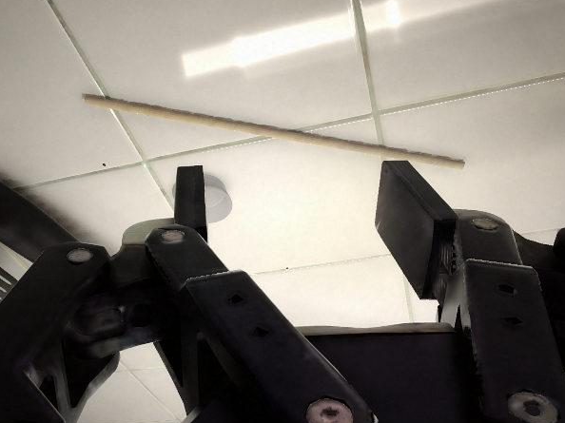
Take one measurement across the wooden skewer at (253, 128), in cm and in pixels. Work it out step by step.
True size ≈ 18.0 cm
Edge pixels: (84, 99), (463, 166)
Apparent size = √((463 - 84)² + (166 - 99)²) = 385 px
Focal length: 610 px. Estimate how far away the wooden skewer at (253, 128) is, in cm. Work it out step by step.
Distance from the camera = focal length · true size / apparent size = 610 · 18.0 / 385 = 28.5 cm
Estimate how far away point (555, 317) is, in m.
0.12
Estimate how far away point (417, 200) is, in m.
0.14
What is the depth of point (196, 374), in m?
0.10
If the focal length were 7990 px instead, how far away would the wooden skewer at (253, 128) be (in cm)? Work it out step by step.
Distance from the camera = focal length · true size / apparent size = 7990 · 18.0 / 385 = 373.6 cm
